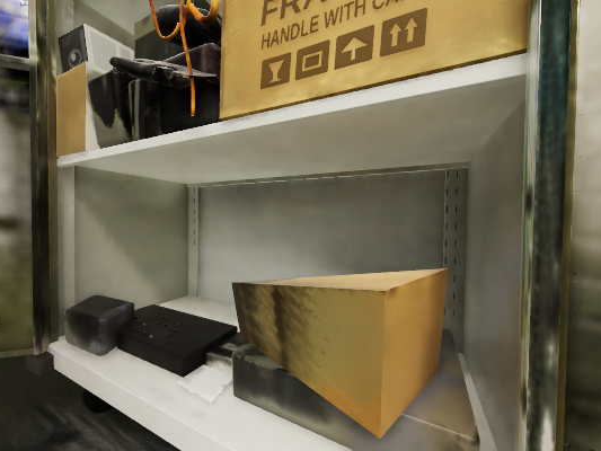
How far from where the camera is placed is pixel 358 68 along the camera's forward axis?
25.3 cm

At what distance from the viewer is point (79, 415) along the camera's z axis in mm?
586

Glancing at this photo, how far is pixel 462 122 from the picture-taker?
1.052ft

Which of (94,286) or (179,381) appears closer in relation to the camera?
(179,381)

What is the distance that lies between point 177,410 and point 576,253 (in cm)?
50.5

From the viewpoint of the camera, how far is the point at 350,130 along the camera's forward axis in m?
0.353

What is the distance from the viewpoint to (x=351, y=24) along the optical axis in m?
0.256

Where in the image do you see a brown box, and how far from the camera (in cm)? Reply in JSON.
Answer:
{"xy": [319, 341], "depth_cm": 28.3}

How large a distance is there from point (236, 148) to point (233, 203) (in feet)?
1.327

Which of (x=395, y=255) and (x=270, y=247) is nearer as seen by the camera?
(x=395, y=255)

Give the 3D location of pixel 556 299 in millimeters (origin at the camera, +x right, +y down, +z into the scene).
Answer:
(165, 48, 154)

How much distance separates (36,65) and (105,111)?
0.220 m

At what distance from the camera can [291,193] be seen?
2.405 ft

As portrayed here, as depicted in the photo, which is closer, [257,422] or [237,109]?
[237,109]

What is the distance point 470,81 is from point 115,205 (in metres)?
0.847

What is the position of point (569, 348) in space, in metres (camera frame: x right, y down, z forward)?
(0.187, 0.086, 0.166)

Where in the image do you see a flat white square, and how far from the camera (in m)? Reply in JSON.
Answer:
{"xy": [209, 388], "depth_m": 0.410}

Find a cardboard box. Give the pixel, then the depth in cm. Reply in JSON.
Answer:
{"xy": [72, 107], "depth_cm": 52.1}

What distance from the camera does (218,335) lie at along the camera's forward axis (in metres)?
0.526

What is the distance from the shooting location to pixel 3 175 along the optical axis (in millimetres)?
522
